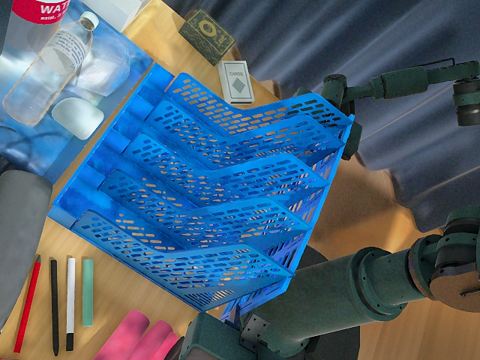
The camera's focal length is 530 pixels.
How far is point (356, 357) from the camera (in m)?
1.540
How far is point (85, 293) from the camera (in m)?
0.799
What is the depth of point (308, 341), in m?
1.468
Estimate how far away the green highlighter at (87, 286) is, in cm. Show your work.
Actual size ≈ 10.1 cm
Edges: (87, 258), (87, 326)
Size in the image = 326 − 258 = 68 px
Distance = focal length × actual size / size in the image = 530 × 10.1 / 68 = 78.7 cm
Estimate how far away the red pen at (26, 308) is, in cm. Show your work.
Actual size ≈ 13.9 cm
Edges: (16, 353), (39, 255)
Size in the image = √((39 − 16)² + (353 − 255)²) = 101 px
Distance = focal length × actual size / size in the image = 530 × 13.9 / 101 = 72.9 cm
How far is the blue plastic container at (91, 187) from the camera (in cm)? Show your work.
Actual size ≈ 34.3 cm
Edges: (148, 279), (256, 107)
Size in the image = √((256 − 148)² + (279 − 107)²) = 203 px
Distance = focal length × actual size / size in the image = 530 × 34.3 / 203 = 89.6 cm
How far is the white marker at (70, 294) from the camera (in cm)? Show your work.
Actual size ≈ 13.5 cm
Edges: (69, 351), (71, 258)
Size in the image = √((71 − 69)² + (351 − 258)²) = 93 px
Distance = focal length × actual size / size in the image = 530 × 13.5 / 93 = 76.9 cm
